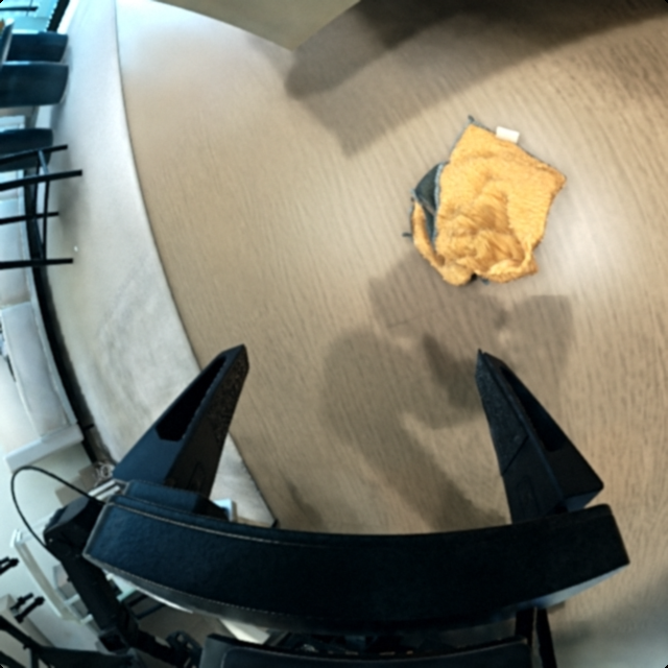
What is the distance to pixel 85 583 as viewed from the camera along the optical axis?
29.6cm

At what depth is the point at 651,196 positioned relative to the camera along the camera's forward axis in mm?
164

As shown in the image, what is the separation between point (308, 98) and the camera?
1.028 ft

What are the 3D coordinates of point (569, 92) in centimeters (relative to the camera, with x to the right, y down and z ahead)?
(20.8, -21.4, 17.5)

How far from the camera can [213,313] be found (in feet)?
1.68

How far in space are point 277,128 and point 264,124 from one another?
25 mm

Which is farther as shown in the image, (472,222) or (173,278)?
(173,278)

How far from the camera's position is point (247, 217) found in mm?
413

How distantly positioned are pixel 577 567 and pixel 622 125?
0.33 m

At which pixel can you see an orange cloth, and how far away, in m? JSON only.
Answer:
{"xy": [496, 208], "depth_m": 0.219}

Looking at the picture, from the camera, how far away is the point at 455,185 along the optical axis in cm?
23.9

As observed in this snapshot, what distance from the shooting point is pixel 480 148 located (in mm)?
229

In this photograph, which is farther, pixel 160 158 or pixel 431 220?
pixel 160 158

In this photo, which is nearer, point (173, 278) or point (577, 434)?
point (577, 434)

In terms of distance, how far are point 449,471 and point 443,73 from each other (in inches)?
17.25

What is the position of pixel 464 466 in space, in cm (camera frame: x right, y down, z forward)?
(15.4, 15.6, 33.9)

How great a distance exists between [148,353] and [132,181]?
1.335 ft

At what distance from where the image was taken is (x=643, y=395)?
20.8 centimetres
